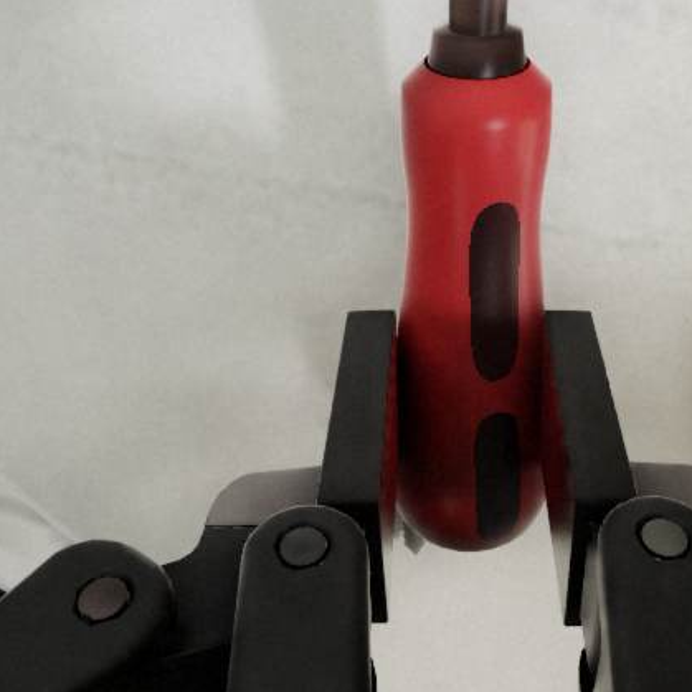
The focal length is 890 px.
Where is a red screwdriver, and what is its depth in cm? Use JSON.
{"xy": [458, 476], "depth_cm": 12.6}
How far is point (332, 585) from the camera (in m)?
0.081
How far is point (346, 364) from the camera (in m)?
0.115
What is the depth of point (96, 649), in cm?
7.7
